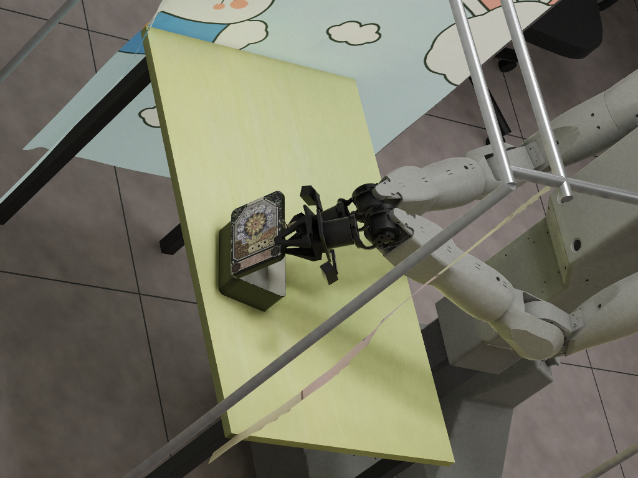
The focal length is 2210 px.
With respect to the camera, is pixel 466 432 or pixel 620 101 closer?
pixel 620 101

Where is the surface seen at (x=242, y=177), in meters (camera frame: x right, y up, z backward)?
(-0.164, 0.133, -4.745)

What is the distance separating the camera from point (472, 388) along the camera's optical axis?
206.75 inches

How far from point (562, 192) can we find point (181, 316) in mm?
2012

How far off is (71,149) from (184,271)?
0.65 meters

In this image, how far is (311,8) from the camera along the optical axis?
4.85 meters

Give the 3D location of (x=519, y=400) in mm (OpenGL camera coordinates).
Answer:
(484, -390, -5317)

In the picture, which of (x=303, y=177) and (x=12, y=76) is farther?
(x=12, y=76)

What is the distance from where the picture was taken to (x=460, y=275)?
4.45m

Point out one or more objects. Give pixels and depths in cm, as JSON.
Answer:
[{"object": "printed metal box", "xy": [252, 276], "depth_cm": 460.1}, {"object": "pinkish-beige strip", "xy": [320, 382], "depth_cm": 415.9}]

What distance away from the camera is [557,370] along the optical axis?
6.32m

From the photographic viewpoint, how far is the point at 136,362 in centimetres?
531.8

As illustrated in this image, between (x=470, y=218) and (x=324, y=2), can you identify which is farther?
(x=324, y=2)

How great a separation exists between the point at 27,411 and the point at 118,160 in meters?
0.66

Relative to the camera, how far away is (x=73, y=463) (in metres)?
5.04

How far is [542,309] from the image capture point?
14.963ft

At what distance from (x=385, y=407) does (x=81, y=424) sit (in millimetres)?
832

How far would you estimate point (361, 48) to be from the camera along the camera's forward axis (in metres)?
5.06
